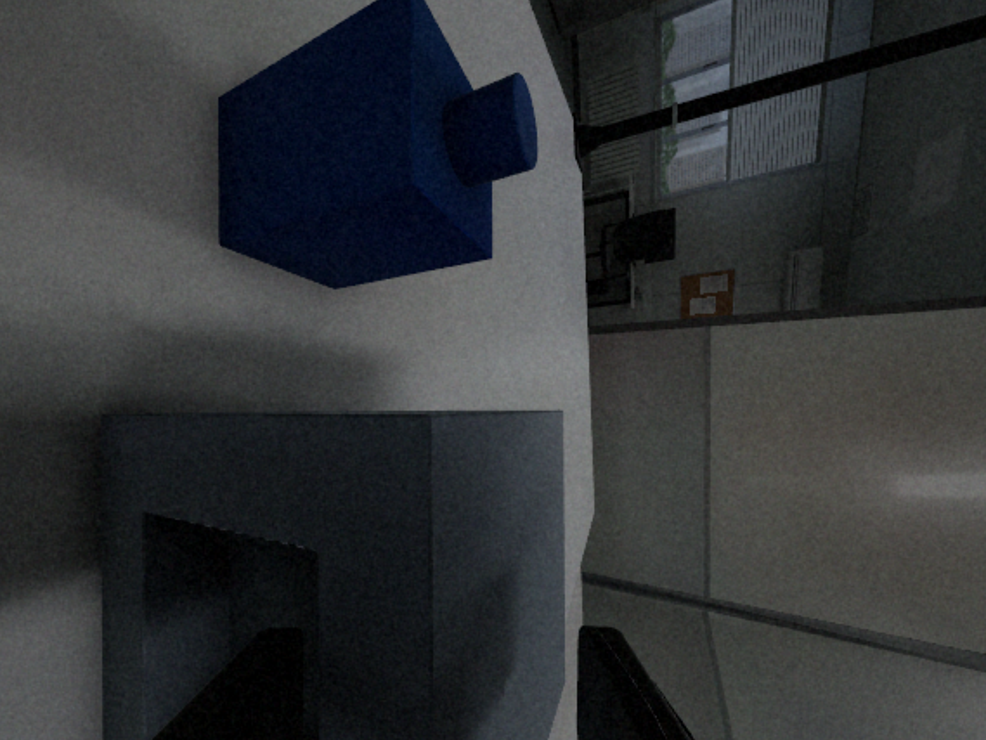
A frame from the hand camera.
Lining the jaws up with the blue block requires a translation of 0 inches to the left and 4 inches up.
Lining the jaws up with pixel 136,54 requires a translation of 3 inches to the left and 5 inches up.
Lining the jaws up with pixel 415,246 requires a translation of 0 inches to the left and 4 inches up.
